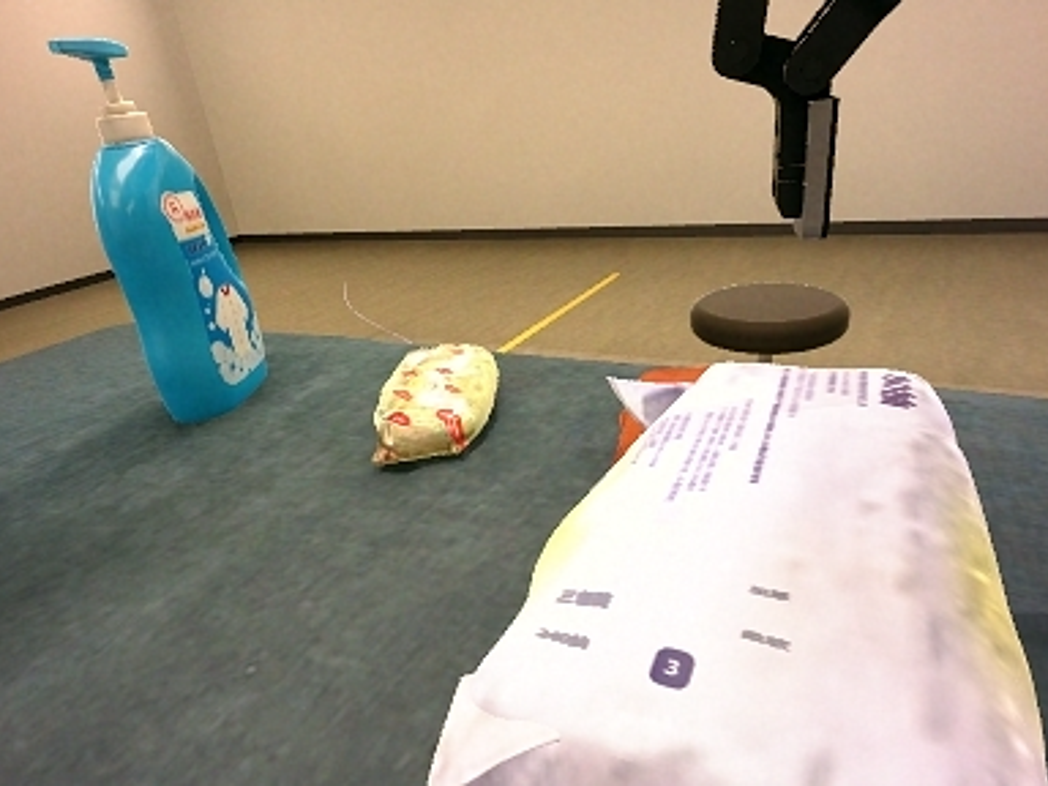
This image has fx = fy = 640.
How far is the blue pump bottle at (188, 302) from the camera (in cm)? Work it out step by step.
True size ~ 21.7 cm
Edge pixels: (127, 142), (230, 412)
Apparent size = sqrt((230 - 127)**2 + (412 - 142)**2) = 289 px
Distance from the camera = focal length * true size / apparent size = 640 * 21.7 / 289 = 48.1 cm
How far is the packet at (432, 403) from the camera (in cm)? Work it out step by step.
True size ~ 8.3 cm
Edge pixels: (377, 410), (493, 397)
Apparent size = sqrt((493 - 377)**2 + (410 - 397)**2) = 117 px
Distance from the camera = focal length * true size / apparent size = 640 * 8.3 / 117 = 45.4 cm
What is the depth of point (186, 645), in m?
0.296
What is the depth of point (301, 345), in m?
0.693
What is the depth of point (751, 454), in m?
0.199
